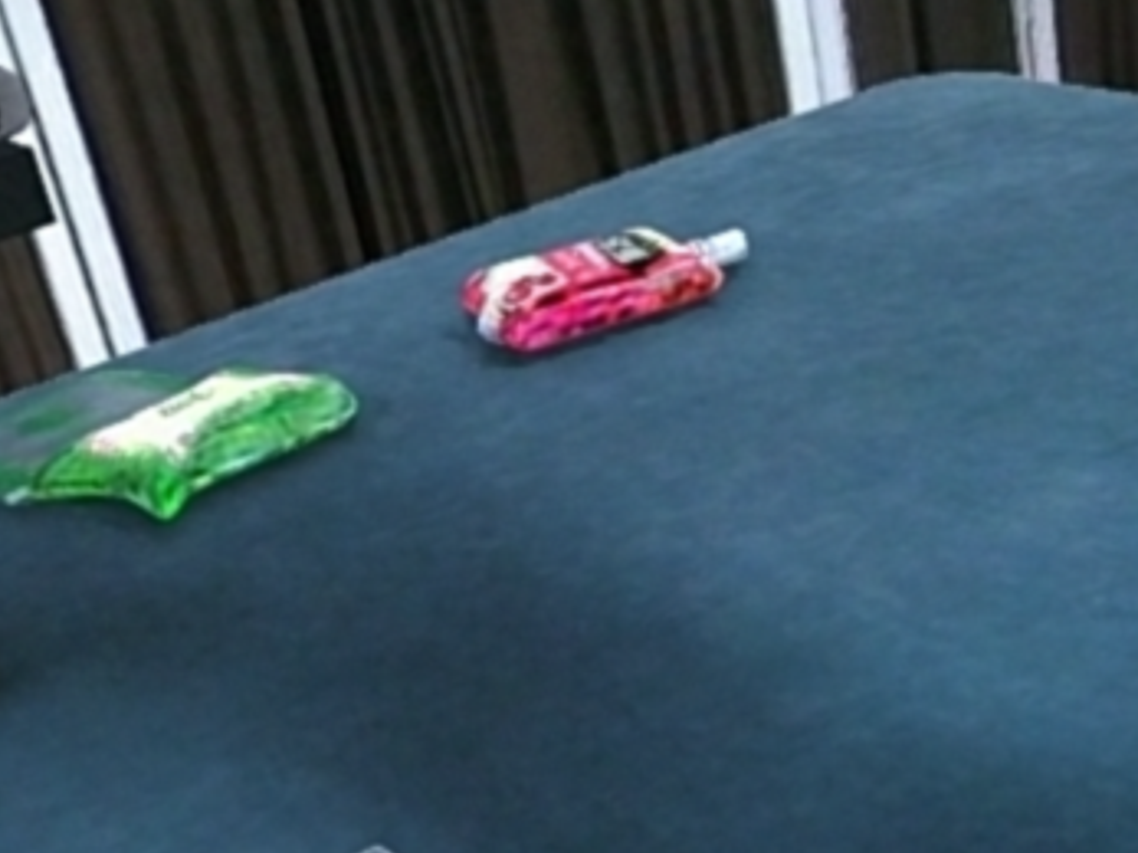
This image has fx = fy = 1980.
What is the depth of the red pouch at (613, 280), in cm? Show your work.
True span: about 10.9 cm
Endpoints: (478, 317), (707, 255)
Span in the image = sqrt((707 - 478)^2 + (317 - 255)^2) = 237 px
Depth = focal length * true span / span in the image = 1980 * 10.9 / 237 = 91.1 cm
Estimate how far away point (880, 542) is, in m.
0.68
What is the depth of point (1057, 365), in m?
0.78
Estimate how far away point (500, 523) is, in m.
0.75
